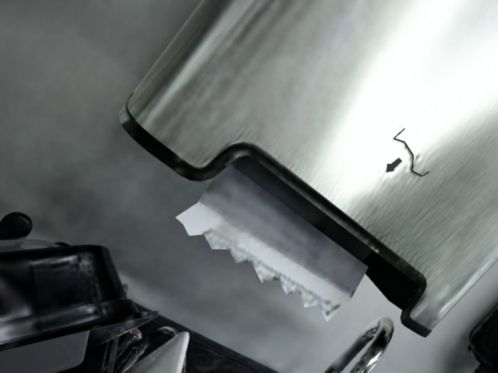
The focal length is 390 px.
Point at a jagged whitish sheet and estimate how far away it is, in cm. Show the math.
Position in the image: (279, 243)
Edge pixels: (255, 269), (296, 213)
Apparent span = √((296 - 255)² + (269 - 213)²) = 69 px
Actual span ≈ 6.2 cm
Distance from the camera = focal length · actual span / apparent span = 390 · 6.2 / 69 = 35.0 cm
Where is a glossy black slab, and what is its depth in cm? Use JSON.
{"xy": [24, 299], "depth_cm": 19.2}
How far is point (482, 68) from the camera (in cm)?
26.7
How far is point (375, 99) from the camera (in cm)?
25.7
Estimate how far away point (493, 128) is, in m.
0.287
